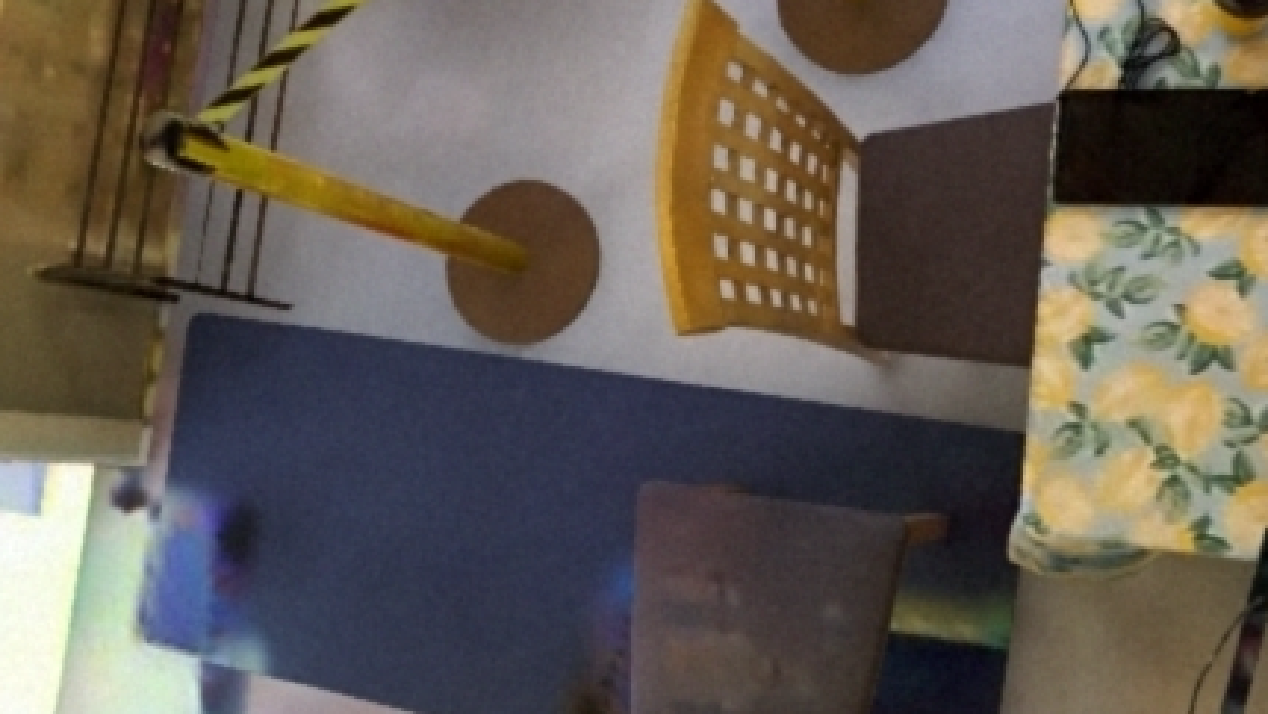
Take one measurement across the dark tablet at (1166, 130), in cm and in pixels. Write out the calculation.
True size ≈ 14.6 cm
Edges: (1166, 88), (1166, 205)
Size in pixels = 205 - 88 = 117 px
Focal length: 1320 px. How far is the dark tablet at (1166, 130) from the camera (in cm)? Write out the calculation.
Distance from the camera = focal length × true size / size in pixels = 1320 × 14.6 / 117 = 164.7 cm
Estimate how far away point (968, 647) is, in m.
2.33
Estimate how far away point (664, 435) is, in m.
2.55
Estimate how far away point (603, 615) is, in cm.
253.9
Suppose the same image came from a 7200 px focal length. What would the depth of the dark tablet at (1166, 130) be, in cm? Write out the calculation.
Distance from the camera = focal length × true size / size in pixels = 7200 × 14.6 / 117 = 898.5 cm
